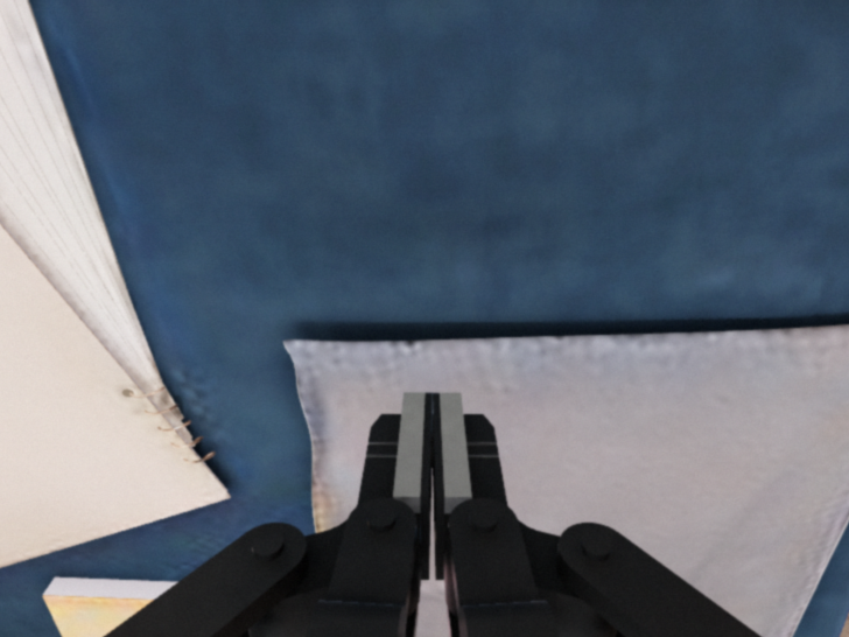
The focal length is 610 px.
fingertips nearer pixel (465, 385) or pixel (669, 140): Pixel (465, 385).
Tool tip up/down in camera frame to pixel (439, 165): Up.
forward end effector travel left to pixel (439, 165): 8.6 centimetres.
